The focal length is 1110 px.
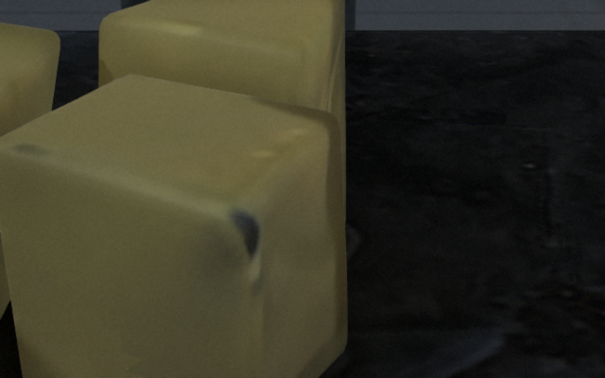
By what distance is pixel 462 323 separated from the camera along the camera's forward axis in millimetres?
345

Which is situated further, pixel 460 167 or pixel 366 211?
pixel 460 167

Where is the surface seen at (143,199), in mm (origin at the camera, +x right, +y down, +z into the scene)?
(-37, 3, 260)

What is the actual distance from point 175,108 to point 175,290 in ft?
0.178

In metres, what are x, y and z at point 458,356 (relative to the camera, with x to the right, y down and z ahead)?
(0.047, 0.050, 0.331)

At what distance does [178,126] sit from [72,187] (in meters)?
0.034

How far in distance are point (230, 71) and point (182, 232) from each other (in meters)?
0.079

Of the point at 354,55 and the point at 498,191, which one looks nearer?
the point at 498,191

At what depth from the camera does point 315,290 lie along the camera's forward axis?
299 millimetres

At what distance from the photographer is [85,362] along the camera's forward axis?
0.977 ft

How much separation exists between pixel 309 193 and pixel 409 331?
80mm

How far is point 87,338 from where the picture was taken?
0.962ft

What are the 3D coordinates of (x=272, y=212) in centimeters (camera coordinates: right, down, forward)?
(-0.7, 0.5, 26.1)

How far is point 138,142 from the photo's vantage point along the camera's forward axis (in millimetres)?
278

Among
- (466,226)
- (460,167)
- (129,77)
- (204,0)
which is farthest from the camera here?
(460,167)

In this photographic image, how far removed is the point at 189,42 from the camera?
0.325m

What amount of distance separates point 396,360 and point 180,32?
0.383 feet

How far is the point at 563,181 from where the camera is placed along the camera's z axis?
0.423 m

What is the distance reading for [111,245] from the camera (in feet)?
0.894

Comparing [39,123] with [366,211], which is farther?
[366,211]

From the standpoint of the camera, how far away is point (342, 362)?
0.329 meters

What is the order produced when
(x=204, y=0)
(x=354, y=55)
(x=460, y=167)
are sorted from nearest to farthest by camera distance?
(x=204, y=0), (x=460, y=167), (x=354, y=55)

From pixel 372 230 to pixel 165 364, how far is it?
127mm
